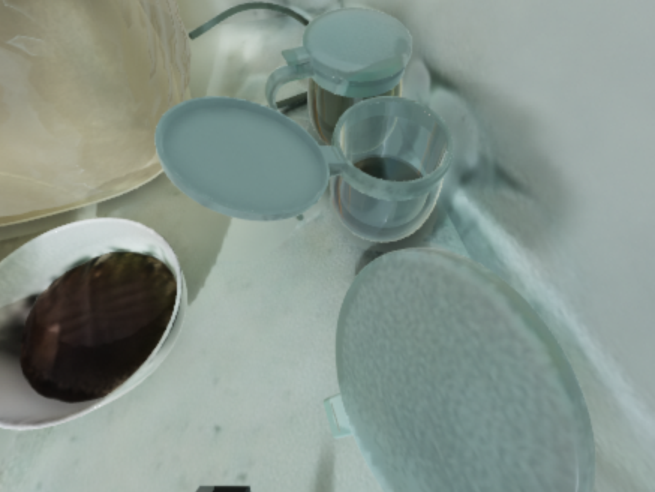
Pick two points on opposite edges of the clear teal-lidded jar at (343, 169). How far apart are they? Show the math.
Real size ≈ 15.3 cm
Opposite edges: (162, 169), (447, 169)
Size in pixels = 447 − 162 = 285 px
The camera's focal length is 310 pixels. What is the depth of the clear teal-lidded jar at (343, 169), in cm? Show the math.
Depth = focal length × real size ÷ size in pixels = 310 × 15.3 ÷ 285 = 16.6 cm
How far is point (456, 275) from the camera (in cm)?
8.2
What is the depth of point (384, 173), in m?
0.267
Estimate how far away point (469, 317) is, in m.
0.079
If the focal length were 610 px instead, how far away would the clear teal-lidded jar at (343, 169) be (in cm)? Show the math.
Depth = focal length × real size ÷ size in pixels = 610 × 15.3 ÷ 285 = 32.7 cm
